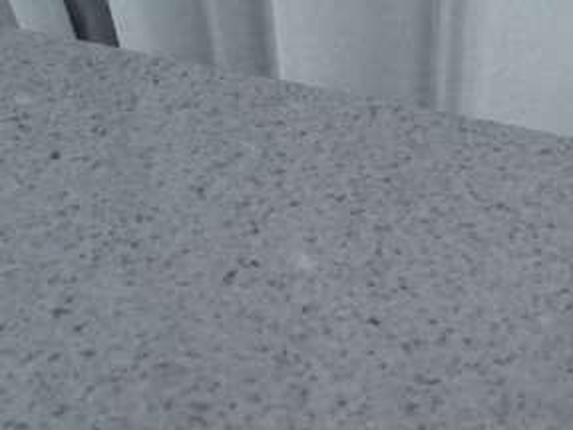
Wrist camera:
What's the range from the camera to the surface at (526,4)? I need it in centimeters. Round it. 32 centimeters
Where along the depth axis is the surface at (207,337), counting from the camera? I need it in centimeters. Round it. 27 centimeters
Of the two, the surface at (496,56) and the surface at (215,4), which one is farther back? the surface at (215,4)
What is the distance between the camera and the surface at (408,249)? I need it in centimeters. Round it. 29 centimeters
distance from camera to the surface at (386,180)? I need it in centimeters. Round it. 32 centimeters
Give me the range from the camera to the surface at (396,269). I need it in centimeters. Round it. 28 centimeters
